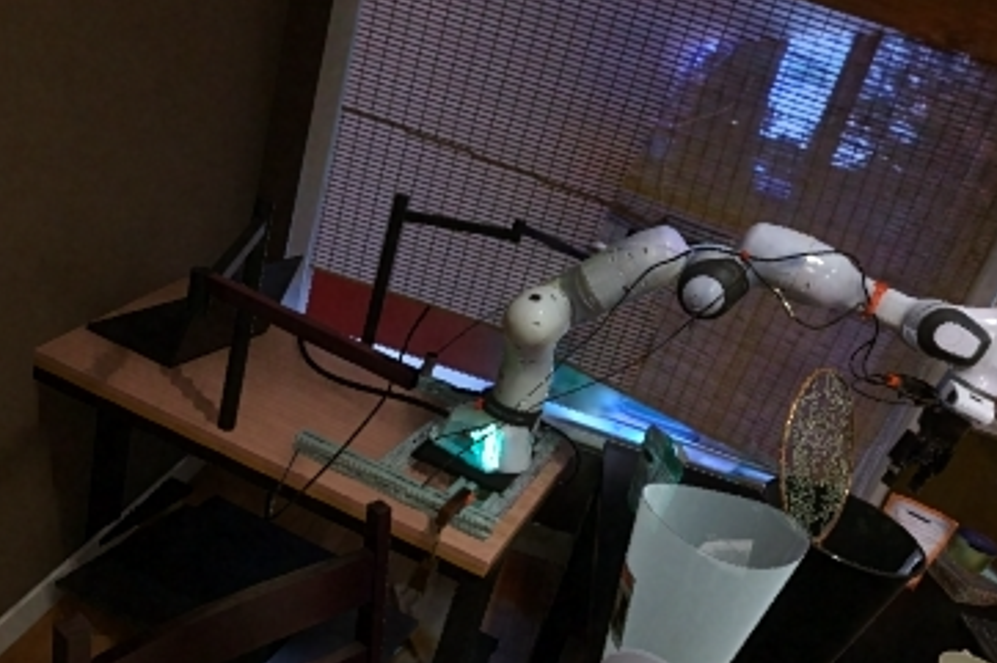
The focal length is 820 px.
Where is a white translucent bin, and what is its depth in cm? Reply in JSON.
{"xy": [703, 609], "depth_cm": 109.6}
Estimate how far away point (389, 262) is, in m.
1.99
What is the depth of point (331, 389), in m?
1.90
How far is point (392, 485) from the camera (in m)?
1.55
